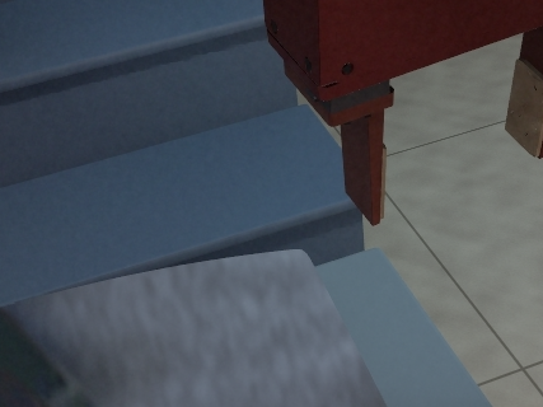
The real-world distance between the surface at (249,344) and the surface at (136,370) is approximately 0.08 metres.
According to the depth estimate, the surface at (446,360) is 0.63 metres from the camera.
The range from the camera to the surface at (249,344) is 0.60 metres.
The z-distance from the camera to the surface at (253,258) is 0.64 metres.
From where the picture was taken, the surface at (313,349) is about 0.60 metres away.
